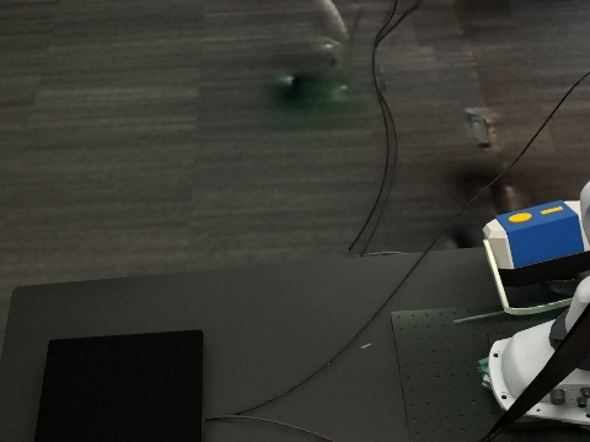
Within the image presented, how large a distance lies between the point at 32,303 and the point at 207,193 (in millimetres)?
1234

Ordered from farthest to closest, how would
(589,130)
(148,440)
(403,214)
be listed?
(589,130), (403,214), (148,440)

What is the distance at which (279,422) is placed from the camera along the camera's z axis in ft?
4.711

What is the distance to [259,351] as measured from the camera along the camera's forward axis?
60.89 inches

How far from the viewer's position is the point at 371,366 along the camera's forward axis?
1519mm

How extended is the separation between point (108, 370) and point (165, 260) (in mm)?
1189

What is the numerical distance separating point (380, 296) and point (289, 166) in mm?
1326

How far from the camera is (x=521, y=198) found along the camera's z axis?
2.755 meters

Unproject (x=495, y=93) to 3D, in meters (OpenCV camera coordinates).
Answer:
(0.712, -0.451, 3.083)

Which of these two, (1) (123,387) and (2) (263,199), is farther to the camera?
(2) (263,199)

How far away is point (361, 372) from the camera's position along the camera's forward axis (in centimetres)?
151.2

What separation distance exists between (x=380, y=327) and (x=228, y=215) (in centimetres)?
125.8

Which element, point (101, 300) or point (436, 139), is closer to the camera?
point (101, 300)

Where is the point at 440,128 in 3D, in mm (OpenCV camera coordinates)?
(499, -318, 2979)

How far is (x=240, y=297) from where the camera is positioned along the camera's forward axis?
5.327 ft

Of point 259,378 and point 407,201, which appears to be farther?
point 407,201

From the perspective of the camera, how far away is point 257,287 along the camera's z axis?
1.637 meters

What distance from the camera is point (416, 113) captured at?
3032 millimetres

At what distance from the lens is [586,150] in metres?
2.883

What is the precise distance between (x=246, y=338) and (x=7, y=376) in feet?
1.395

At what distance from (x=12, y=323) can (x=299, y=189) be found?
1.357 m

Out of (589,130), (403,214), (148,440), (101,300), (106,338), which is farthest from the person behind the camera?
(589,130)

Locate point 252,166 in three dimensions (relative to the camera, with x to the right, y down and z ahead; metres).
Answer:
(-0.141, -0.182, 2.895)
